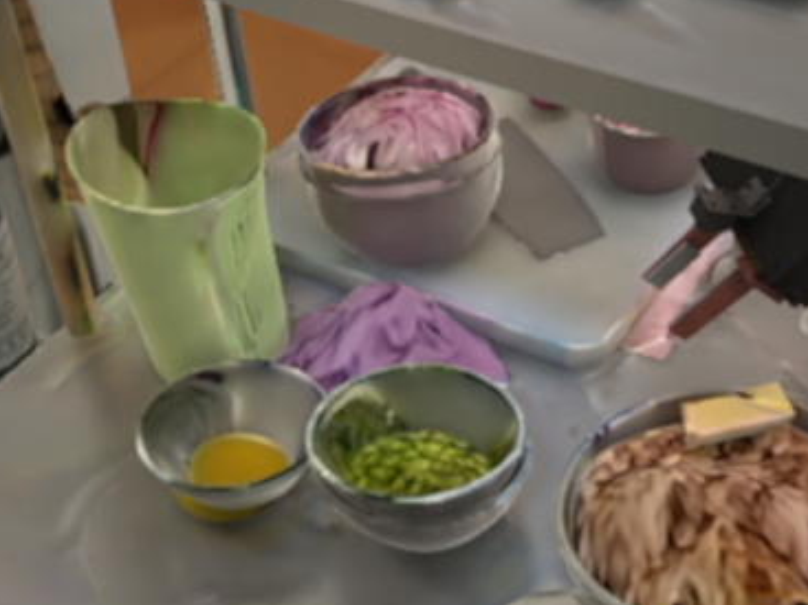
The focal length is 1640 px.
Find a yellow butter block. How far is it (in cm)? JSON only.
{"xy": [725, 425], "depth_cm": 116.9}
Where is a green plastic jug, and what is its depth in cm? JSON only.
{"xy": [168, 214], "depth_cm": 124.7}
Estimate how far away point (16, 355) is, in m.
2.459
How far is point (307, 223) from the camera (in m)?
1.524
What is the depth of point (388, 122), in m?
1.392
